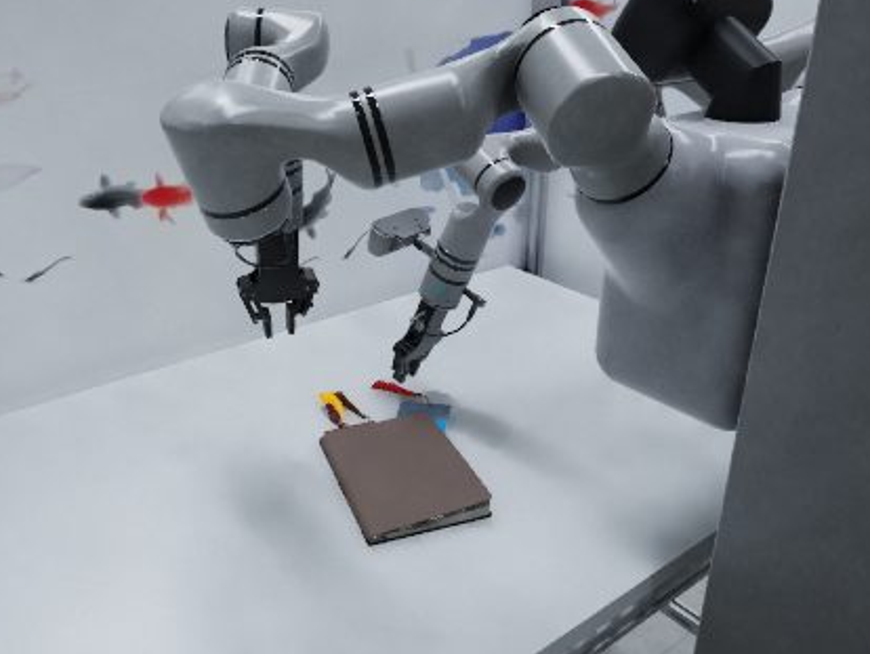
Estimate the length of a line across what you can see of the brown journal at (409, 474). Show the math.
Physical span ≈ 15.1 cm
Opposite edges: (342, 492), (466, 460)
Span in the image = sqrt((466 - 342)^2 + (492 - 460)^2) = 128 px
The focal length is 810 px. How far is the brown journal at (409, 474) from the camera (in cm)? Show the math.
Depth = focal length * physical span / span in the image = 810 * 15.1 / 128 = 95.6 cm
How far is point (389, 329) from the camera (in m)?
1.37
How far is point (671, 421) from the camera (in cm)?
109.6
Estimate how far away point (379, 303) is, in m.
1.47
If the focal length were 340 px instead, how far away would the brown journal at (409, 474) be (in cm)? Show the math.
Depth = focal length * physical span / span in the image = 340 * 15.1 / 128 = 40.1 cm
